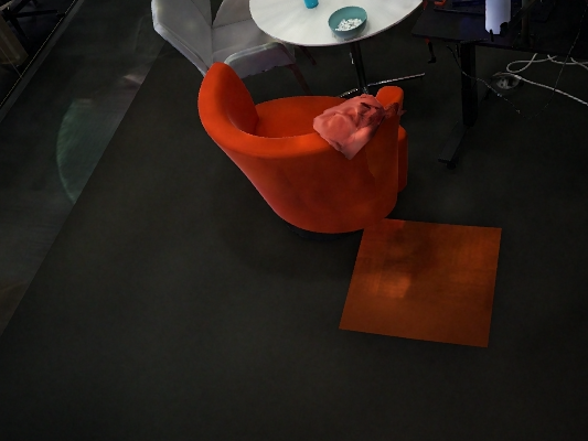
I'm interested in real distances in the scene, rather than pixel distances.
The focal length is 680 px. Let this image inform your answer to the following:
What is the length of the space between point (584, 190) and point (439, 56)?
48.04 inches

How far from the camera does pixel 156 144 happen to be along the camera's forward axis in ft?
13.188

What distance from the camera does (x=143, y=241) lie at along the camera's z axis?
3.572 metres

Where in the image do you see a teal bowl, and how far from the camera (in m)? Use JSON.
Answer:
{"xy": [360, 11], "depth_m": 3.009}

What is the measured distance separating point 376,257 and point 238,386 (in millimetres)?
855

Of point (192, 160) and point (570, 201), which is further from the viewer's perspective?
point (192, 160)

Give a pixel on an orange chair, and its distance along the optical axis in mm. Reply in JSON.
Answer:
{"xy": [269, 150], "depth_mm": 2655}

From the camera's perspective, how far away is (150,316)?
10.714ft

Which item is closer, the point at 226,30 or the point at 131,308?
the point at 131,308

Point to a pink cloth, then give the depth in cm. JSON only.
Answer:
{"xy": [339, 126], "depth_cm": 256.4}

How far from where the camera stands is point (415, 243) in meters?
3.154

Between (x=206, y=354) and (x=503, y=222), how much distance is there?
58.04 inches

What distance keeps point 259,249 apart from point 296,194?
0.543m

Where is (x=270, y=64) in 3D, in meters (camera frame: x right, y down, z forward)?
(-0.118, -0.797, 3.478)

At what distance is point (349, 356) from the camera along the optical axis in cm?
288.7

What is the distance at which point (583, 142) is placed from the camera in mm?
3273

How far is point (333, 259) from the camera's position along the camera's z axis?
10.532 feet

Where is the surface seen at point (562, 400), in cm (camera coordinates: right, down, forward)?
(100.9, 67.9, 256.3)

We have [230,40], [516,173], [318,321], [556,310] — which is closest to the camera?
[556,310]

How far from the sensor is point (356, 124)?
8.403 ft
